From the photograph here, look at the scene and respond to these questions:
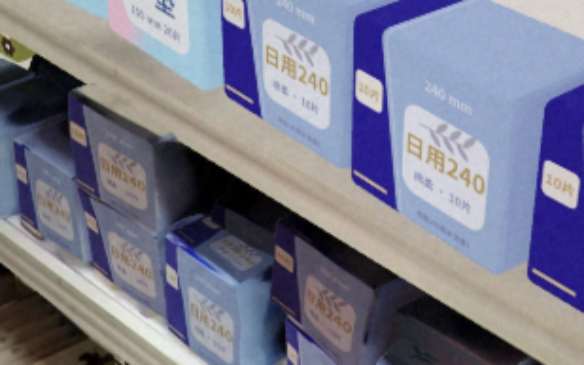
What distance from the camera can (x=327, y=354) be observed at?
1177 mm

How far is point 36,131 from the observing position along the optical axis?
4.793 feet

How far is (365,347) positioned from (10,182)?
0.55 m

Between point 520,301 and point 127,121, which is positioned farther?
point 127,121

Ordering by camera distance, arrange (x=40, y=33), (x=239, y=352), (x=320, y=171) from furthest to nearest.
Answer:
(x=40, y=33)
(x=239, y=352)
(x=320, y=171)

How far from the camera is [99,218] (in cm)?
136.0

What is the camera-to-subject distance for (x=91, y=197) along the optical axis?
1349 millimetres

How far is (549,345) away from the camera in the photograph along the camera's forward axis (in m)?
0.95

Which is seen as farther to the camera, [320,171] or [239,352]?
[239,352]

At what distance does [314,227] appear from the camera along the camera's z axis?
45.88 inches

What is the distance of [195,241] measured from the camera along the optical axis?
4.186 ft

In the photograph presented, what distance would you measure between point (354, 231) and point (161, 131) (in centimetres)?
25.0

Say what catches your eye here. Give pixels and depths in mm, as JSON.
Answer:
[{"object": "blue pad pack", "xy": [231, 292], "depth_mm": 1220}]

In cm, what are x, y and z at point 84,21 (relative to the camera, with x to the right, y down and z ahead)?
(-20.8, -16.0, 135.1)

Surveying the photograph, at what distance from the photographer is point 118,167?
1.28 m

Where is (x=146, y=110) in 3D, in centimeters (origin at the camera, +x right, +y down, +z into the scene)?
(-13.6, -6.7, 126.4)

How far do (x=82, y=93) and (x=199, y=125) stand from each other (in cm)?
15.7

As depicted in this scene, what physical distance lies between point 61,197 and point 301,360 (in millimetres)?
352
